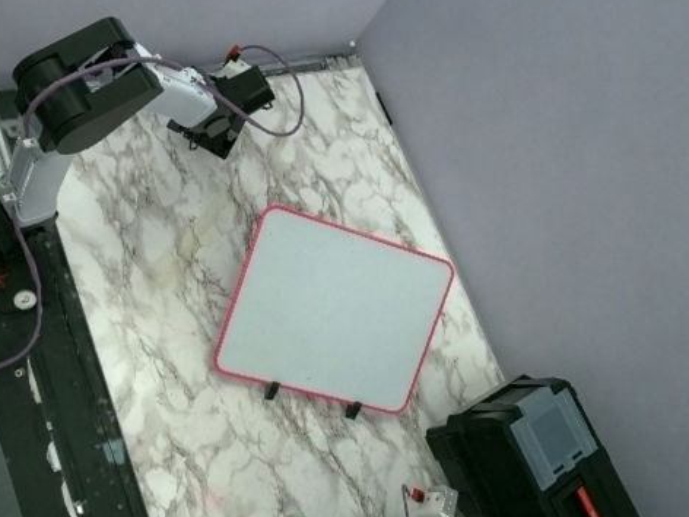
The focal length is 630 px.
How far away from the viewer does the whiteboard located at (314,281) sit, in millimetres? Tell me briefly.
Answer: Close to 1004 mm.
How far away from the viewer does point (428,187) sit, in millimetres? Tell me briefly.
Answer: Close to 1313 mm.
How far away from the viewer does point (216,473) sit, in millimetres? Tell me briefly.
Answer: Close to 958 mm.
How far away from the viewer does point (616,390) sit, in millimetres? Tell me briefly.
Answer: Close to 1078 mm.
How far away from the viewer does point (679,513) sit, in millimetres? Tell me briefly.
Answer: Close to 1046 mm.
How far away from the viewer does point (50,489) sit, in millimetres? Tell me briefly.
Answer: Close to 848 mm.
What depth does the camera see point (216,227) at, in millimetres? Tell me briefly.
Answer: Maybe 1087 mm.
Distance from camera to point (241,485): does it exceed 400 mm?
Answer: Yes
